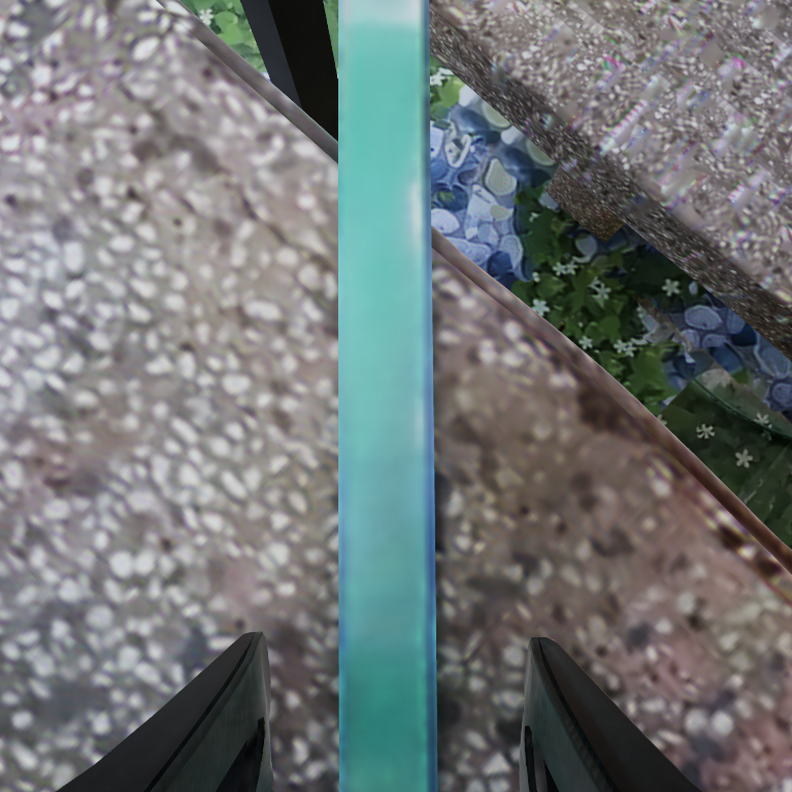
Determine how far the end effector tips are from the teal green strip at (386, 381).
[A] 4.7 centimeters [B] 2.8 centimeters
[A]
Please estimate how far the surface at (368, 637) lies ahead of the gripper tips along its pointing axis.
0.7 centimeters
sideways move needed to align with the surface at (416, 163)?
right: 0.3 centimeters
How far am I from the surface at (339, 84), measured at the fingertips?
[A] 10.2 centimeters [B] 5.6 centimeters [C] 3.1 centimeters [D] 1.7 centimeters
[A]
